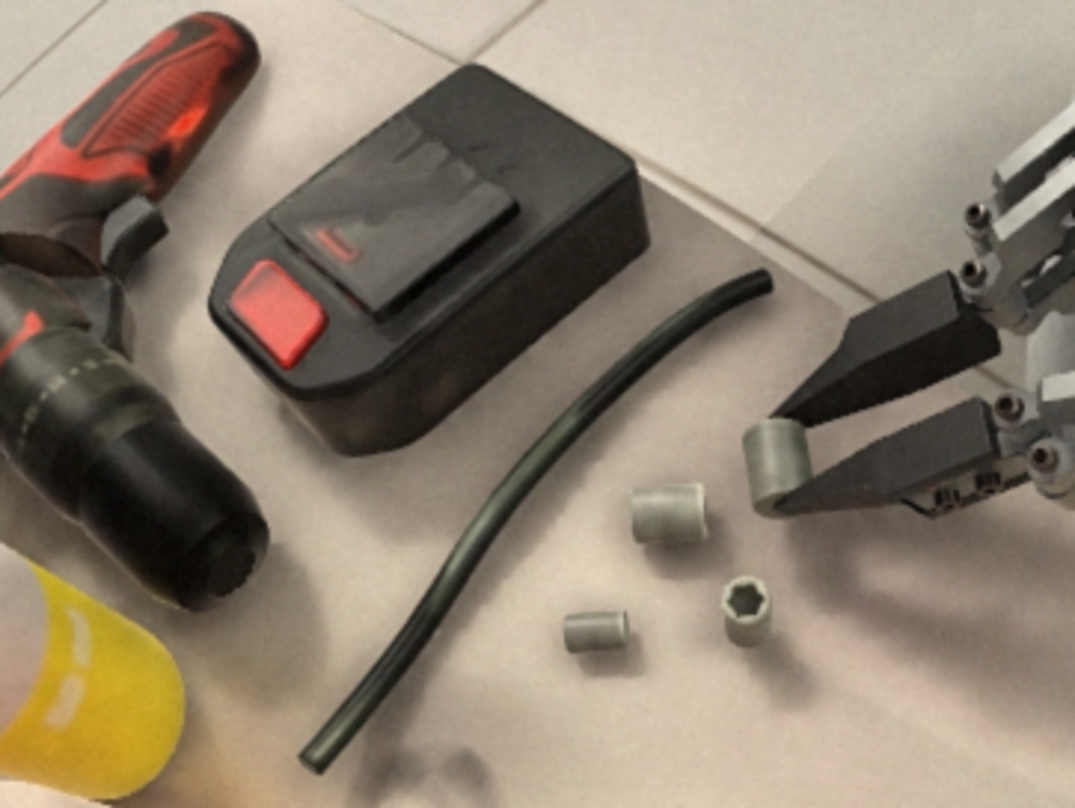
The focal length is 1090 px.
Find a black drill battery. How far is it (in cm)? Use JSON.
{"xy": [393, 239], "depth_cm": 27.0}
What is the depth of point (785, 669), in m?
0.252
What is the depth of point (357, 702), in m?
0.258
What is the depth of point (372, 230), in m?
0.273
